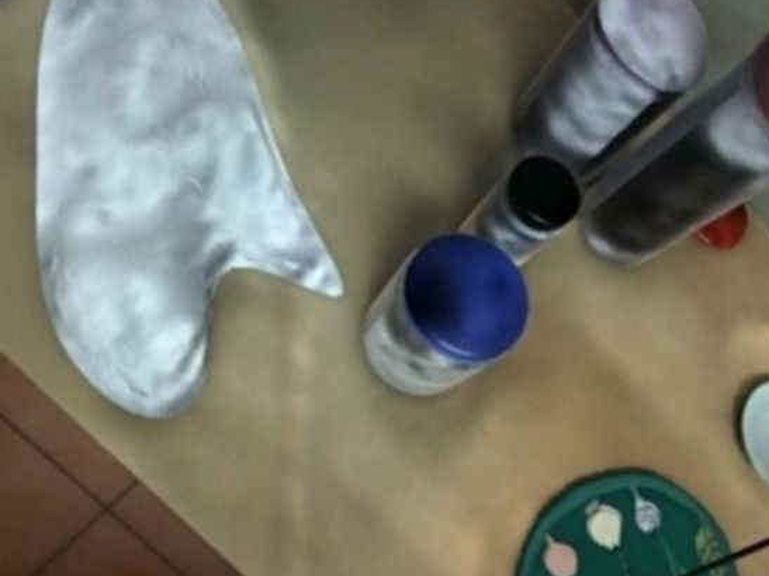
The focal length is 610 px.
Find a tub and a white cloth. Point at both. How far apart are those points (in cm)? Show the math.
Tub: at (432, 335), depth ≈ 32.9 cm
White cloth: at (167, 191), depth ≈ 38.4 cm
Gap across the image ≈ 19.2 cm
Depth gap = 38.4 - 32.9 = 5.5 cm
Total distance = √(gap across the image² + depth gap²) = √(19.2² + 5.5²) = 20.0 cm
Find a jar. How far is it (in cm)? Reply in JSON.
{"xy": [653, 59], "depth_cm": 38.8}
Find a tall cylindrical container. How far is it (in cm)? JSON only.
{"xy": [703, 153], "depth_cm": 38.4}
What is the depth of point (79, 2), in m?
0.382
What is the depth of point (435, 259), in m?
0.338
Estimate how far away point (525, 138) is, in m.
0.485
